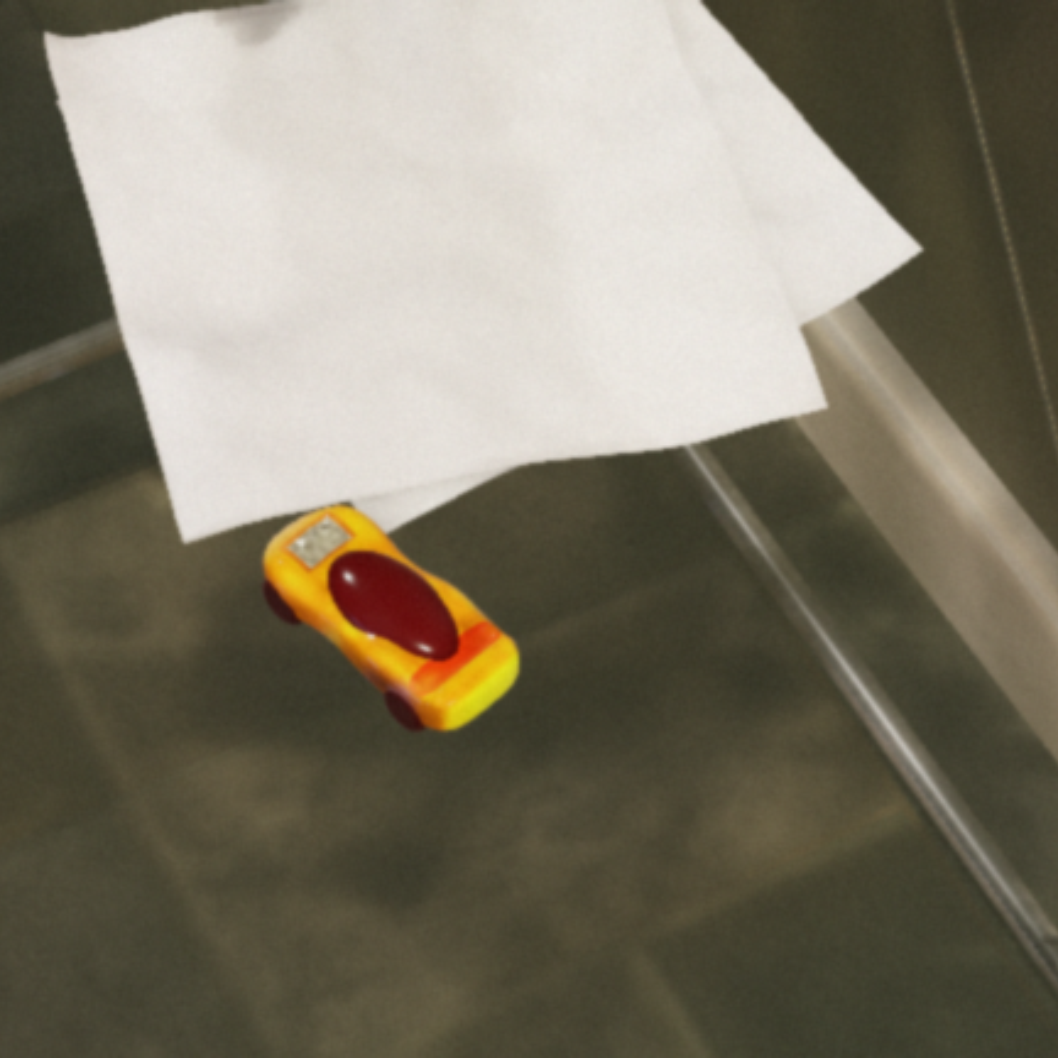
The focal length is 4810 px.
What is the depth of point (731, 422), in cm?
120.9
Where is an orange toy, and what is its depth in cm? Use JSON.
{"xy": [395, 608], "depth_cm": 115.2}
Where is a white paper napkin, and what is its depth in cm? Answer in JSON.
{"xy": [297, 153], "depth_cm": 124.9}
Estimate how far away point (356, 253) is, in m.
1.234
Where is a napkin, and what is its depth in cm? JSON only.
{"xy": [772, 175], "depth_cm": 125.6}
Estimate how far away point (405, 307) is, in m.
1.224
